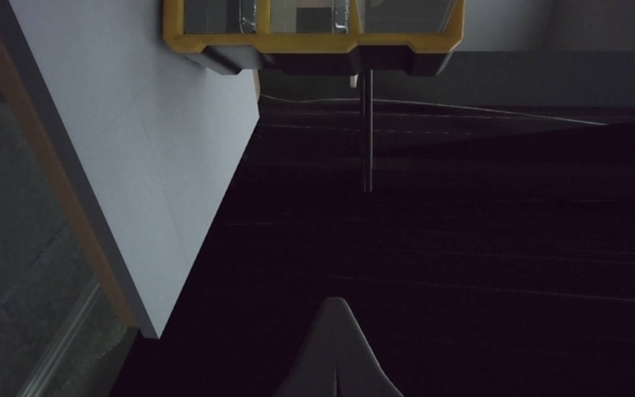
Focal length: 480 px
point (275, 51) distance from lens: 49.6 cm
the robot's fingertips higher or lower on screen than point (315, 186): lower
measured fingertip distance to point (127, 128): 40.7 cm
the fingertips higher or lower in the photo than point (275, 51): lower
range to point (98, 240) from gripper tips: 40.0 cm
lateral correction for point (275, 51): left
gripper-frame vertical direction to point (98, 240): down
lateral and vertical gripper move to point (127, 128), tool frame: left: 19.2 cm and down: 9.9 cm
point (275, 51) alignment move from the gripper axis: left: 5.3 cm and down: 4.5 cm
